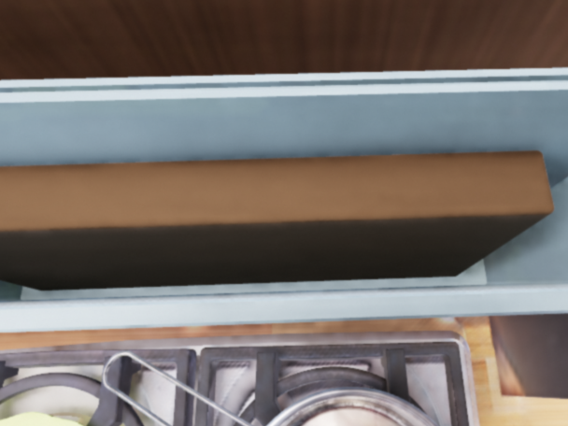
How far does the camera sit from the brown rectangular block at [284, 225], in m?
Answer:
0.116 m
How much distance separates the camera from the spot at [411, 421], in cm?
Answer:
17.3 cm
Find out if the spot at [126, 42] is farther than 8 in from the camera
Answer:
Yes
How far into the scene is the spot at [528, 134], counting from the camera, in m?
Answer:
0.106 m
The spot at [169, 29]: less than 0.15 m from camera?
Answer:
No
